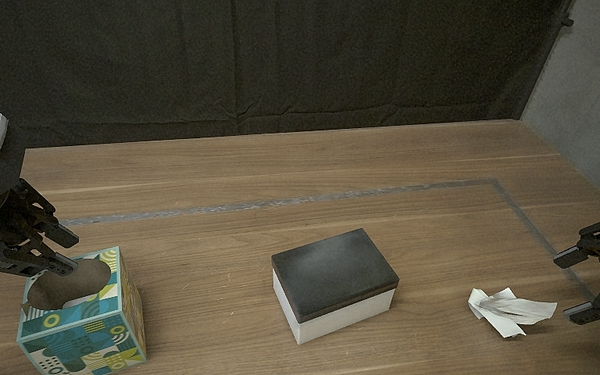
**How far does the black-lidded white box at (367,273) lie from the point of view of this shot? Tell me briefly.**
The distance between the lens and the black-lidded white box at (367,273) is 57.9 centimetres.

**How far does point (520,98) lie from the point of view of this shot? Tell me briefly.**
The distance between the lens and point (520,98) is 105.9 centimetres.

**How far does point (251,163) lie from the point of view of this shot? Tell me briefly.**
The distance between the lens and point (251,163) is 90.9 centimetres.

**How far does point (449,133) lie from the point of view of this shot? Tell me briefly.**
The distance between the lens and point (449,133) is 103.0 centimetres.

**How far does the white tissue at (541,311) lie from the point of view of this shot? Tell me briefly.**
The distance between the lens and the white tissue at (541,311) is 55.4 centimetres.

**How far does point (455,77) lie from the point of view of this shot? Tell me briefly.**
The distance between the lens and point (455,77) is 99.3 centimetres.

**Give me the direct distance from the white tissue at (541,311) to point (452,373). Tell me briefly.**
The distance separating the white tissue at (541,311) and point (452,373) is roughly 15.6 centimetres.

